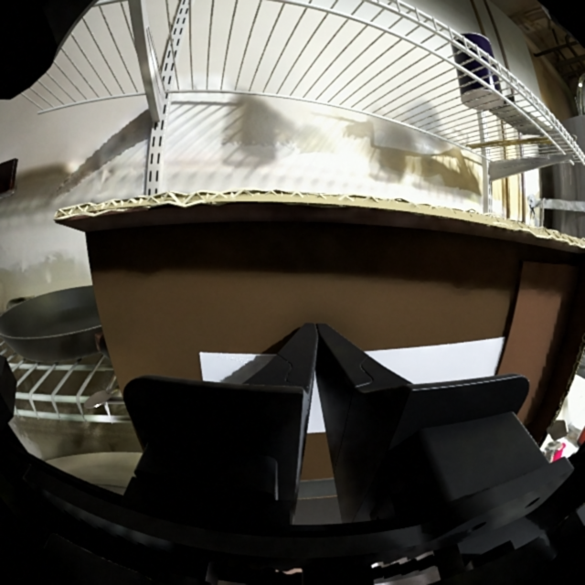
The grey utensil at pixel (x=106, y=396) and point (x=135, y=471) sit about 17 centimetres from each other.
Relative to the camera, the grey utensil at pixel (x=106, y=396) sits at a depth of 16 centimetres.
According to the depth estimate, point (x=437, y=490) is 3 centimetres from the camera.
